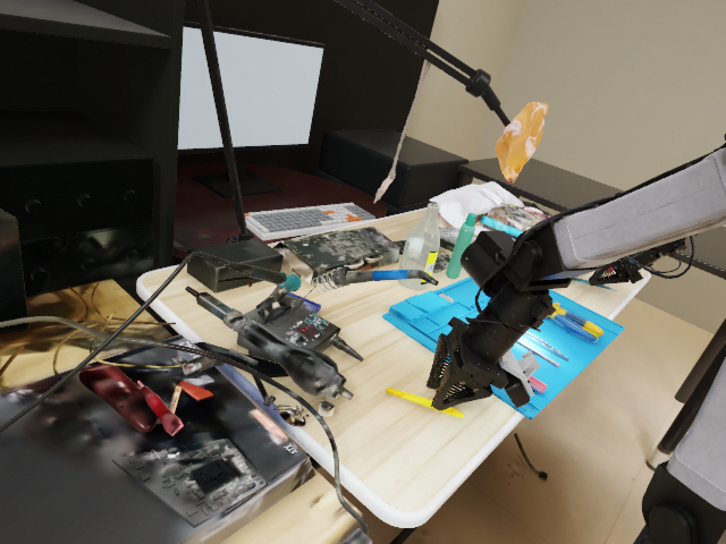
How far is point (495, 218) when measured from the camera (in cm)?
142.8

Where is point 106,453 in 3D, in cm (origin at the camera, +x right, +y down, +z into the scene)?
(-25.2, 17.9, 48.6)

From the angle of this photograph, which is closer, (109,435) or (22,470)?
(22,470)

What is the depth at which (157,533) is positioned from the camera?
1.407 feet

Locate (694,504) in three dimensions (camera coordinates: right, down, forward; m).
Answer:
(0.280, 0.197, 0.418)

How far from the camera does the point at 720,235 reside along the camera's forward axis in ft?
6.083

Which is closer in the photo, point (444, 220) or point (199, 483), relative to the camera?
point (199, 483)

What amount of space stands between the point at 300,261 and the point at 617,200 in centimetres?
57.3

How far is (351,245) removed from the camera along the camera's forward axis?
1.016 meters

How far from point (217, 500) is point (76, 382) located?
0.741 feet

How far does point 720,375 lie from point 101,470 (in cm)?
55.4

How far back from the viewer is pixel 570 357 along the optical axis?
0.879 m

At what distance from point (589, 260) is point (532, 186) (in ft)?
4.865

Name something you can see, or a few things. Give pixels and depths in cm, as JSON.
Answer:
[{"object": "hot air gun", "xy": [306, 360], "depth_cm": 62.7}, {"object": "black soldering station", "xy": [302, 320], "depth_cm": 73.6}, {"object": "soldering iron", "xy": [408, 273], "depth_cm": 69.4}]

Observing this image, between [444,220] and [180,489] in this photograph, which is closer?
[180,489]

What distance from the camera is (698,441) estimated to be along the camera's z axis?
418 mm

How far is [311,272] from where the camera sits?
2.964 ft

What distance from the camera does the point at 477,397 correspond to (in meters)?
0.635
